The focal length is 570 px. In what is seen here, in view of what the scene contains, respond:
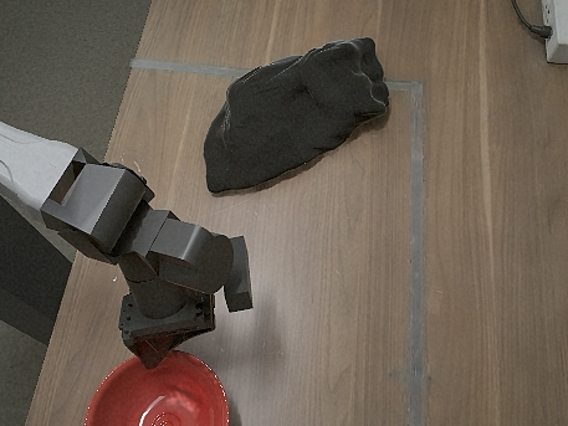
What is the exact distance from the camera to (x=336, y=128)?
820 millimetres

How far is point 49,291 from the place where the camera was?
1.205 m

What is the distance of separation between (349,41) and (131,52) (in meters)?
1.430

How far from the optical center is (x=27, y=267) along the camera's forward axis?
1.113 meters

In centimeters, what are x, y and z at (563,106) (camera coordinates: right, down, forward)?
(42.5, -16.2, 86.1)

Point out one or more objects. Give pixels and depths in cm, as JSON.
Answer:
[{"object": "black crumpled cloth", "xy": [300, 112], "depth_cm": 81.1}]

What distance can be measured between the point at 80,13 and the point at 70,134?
0.562 metres

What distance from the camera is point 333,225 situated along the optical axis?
789 mm

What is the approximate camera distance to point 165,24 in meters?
0.968

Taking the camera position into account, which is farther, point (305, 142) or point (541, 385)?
point (305, 142)

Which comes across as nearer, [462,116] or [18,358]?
[462,116]

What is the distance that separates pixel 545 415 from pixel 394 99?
485 mm

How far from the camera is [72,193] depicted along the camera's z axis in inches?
19.09

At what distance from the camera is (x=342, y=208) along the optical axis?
0.801 m

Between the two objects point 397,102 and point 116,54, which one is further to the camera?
point 116,54

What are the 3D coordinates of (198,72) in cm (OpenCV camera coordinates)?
(-13.8, -22.7, 91.9)

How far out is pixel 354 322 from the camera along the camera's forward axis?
72.8 centimetres

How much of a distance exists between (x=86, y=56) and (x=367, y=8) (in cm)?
143.6
